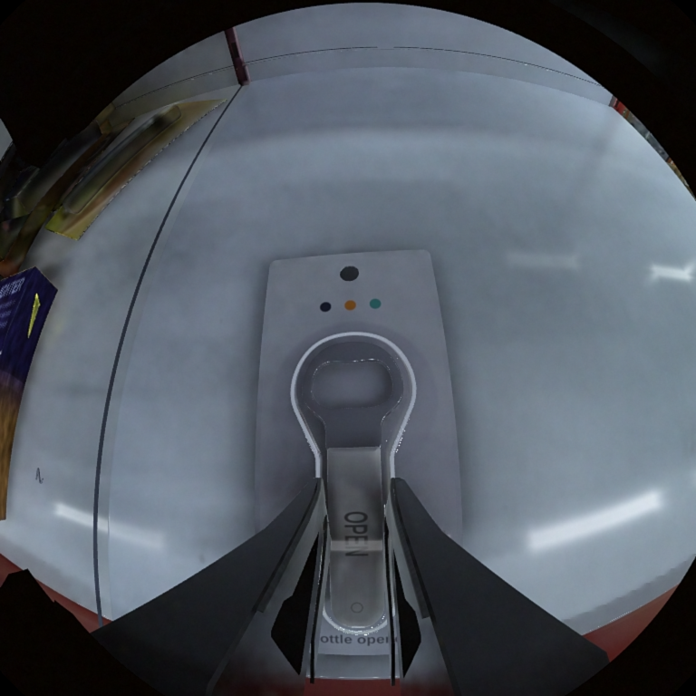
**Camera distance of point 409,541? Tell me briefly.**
The camera is 2.3 inches from point 409,541.

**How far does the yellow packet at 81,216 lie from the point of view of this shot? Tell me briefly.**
Close to 7.9 inches.

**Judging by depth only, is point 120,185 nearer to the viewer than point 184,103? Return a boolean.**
True

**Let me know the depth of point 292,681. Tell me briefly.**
1.8 inches from the camera.

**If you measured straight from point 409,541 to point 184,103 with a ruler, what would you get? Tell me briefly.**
Roughly 17.4 inches.

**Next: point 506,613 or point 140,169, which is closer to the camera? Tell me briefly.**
Point 506,613, it seems.

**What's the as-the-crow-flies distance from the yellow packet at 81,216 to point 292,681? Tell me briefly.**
approx 12.9 inches

